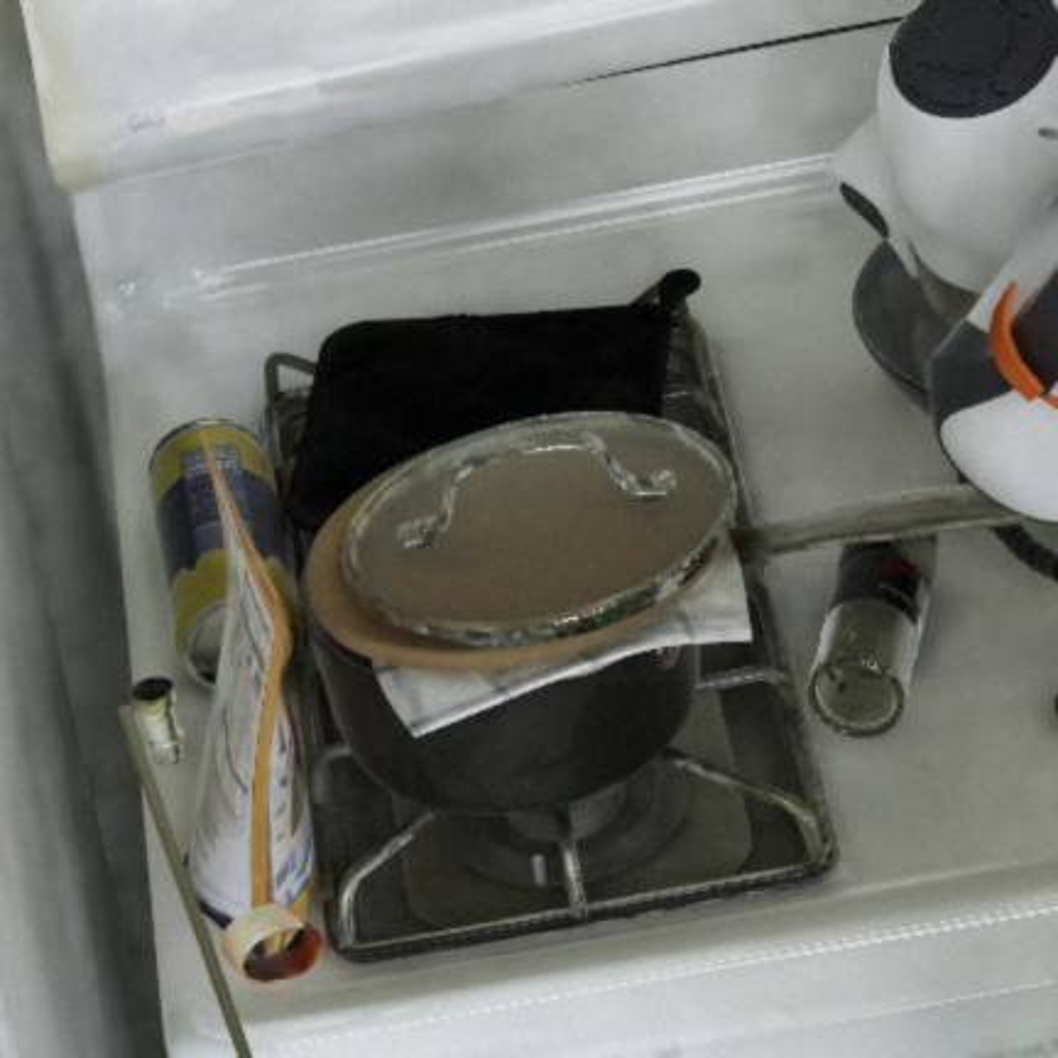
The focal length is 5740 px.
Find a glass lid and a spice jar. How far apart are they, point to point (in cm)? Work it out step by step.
Glass lid: pixel (547, 530), depth ≈ 239.9 cm
Spice jar: pixel (875, 576), depth ≈ 252.0 cm
Gap in the image plane ≈ 15.5 cm
Depth gap = 252.0 − 239.9 = 12.1 cm
Total distance = √(gap in the image plane² + depth gap²) = √(15.5² + 12.1²) = 19.7 cm
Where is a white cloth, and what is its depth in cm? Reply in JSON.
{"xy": [691, 623], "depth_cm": 237.4}
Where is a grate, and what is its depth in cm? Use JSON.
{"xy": [824, 848], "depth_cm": 242.3}
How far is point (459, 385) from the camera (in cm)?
270.2
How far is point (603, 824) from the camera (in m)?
2.506
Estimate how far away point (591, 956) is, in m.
2.388
